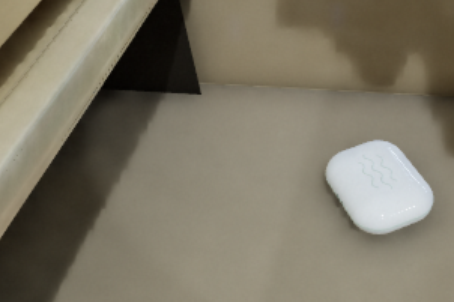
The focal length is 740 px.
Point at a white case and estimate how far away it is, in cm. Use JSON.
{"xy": [369, 170], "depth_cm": 39.6}
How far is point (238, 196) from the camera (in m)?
0.424
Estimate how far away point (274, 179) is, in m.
0.430
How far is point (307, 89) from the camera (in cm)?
48.8
